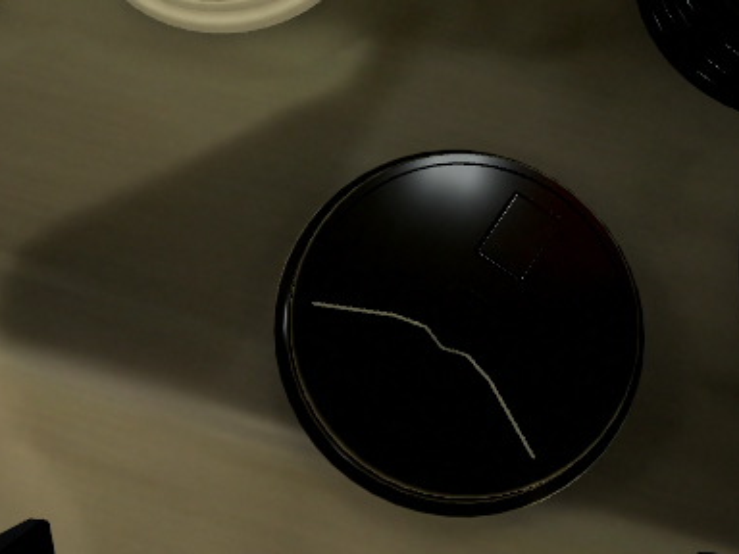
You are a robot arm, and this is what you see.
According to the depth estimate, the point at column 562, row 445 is 15.2 cm from the camera.
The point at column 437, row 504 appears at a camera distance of 16.0 cm.
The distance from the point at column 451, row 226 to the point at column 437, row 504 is 6.7 cm.
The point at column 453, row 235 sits 16.2 cm from the camera.
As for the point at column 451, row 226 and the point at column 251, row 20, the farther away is the point at column 251, row 20.
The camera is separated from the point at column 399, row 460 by 16.0 cm.
